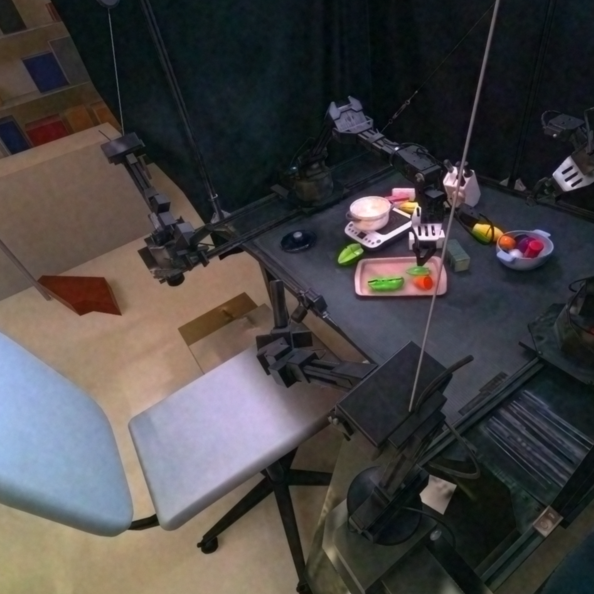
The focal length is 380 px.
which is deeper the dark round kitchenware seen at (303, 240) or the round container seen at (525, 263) the dark round kitchenware
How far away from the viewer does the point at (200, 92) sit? approx. 44.1 inches
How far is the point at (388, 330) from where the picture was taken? approx. 34.4 inches
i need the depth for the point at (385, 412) approx. 12.2 inches
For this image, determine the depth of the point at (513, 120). approx. 42.8 inches
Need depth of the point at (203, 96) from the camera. approx. 44.5 inches
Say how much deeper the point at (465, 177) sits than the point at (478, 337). approx. 10.3 inches
